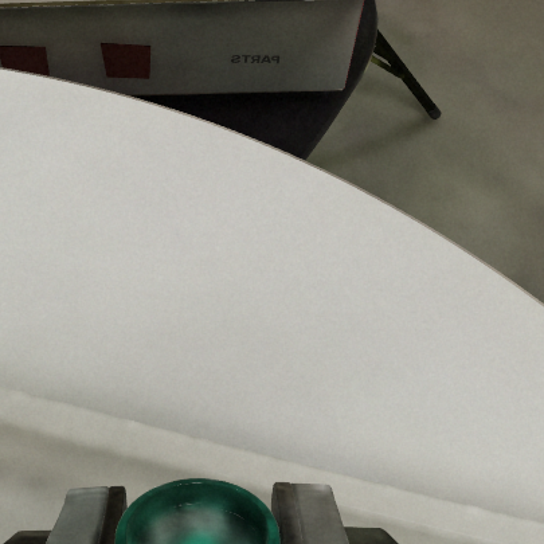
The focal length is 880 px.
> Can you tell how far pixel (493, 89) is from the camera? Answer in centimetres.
Estimated at 133.6 centimetres.
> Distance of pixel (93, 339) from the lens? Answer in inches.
Roughly 13.2 inches.
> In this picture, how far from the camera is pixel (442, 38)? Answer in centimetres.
Roughly 137.5 centimetres.
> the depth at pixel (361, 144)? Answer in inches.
I'd estimate 50.3 inches.
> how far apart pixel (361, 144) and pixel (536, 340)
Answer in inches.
I get 37.6 inches.
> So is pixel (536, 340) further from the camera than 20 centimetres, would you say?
yes
